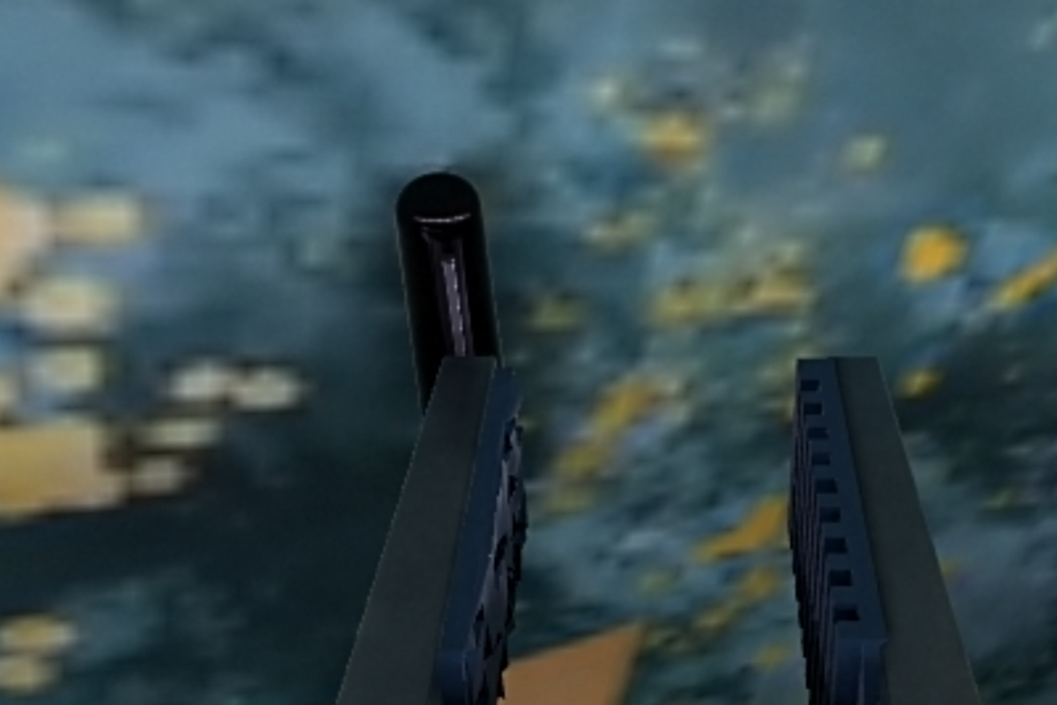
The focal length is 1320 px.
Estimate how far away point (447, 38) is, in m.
0.149
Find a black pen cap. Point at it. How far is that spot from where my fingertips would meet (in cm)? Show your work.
Where the fingertips would meet: pixel (661, 445), depth: about 15.1 cm
Black pen cap: pixel (426, 249), depth: about 15.1 cm
Forward = object depth - fingertip depth = 15.1 - 15.1 = 0.0 cm
Right of the fingertips: about -2.7 cm
Down from the fingertips: about -2.2 cm
Total distance = sqrt(forward^2 + right^2 + down^2) = sqrt(0.0^2 + (-2.7)^2 + (-2.2)^2) = 3.5 cm
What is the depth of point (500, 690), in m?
0.130
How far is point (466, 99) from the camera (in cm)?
15.4
